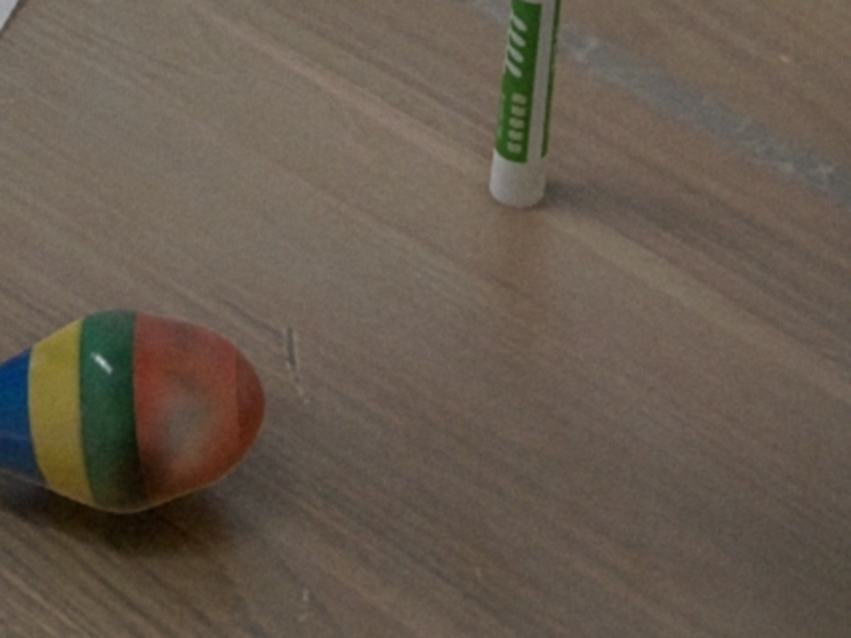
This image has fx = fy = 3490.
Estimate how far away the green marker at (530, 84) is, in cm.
114.1
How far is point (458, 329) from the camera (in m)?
1.119
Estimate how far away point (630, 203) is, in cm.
117.5
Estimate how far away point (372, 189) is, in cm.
117.3
